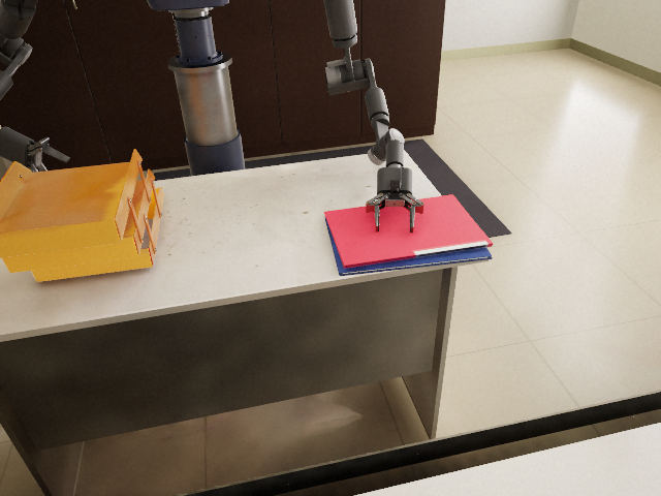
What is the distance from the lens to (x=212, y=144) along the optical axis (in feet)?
5.314

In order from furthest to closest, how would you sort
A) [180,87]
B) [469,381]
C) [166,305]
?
[469,381]
[180,87]
[166,305]

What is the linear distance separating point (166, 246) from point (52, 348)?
0.335 m

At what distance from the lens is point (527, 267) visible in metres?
2.345

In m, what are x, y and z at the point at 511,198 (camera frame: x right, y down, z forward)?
(0.979, -0.265, 2.844)

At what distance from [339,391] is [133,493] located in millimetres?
699

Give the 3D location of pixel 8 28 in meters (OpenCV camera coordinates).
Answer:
(-0.894, -0.610, 1.462)

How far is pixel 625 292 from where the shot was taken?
85.83 inches

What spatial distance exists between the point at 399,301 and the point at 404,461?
0.545 meters

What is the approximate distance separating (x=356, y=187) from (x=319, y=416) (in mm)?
769

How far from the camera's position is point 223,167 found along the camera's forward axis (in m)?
1.663

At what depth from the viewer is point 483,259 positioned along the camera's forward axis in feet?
3.894

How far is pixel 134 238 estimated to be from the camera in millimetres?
1055

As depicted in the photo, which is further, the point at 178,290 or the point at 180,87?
the point at 180,87

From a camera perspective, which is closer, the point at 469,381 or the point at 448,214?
the point at 448,214

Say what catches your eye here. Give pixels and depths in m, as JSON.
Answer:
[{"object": "blue folder", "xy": [346, 272], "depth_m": 1.159}]

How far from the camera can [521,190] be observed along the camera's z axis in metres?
2.915

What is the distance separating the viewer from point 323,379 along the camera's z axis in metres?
1.429
